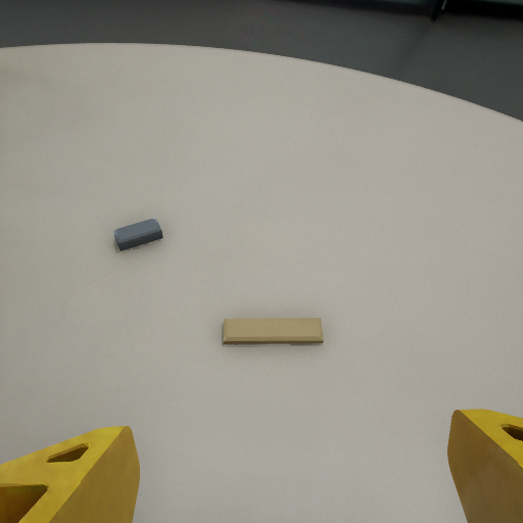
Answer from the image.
The distance from the fingertips to the flat tan block is 10.4 centimetres.
The Euclidean distance from the gripper fingertips to point (162,448) is 9.3 centimetres.
Point (192,369) is positioned to the gripper's left.
For the TCP to aim directly at point (359,515), the required in-plane correction is 2.7 centimetres right and 7.5 centimetres down.
Moving straight along its axis, the tool tip reaches the level of point (359,515) after 3.8 centimetres.
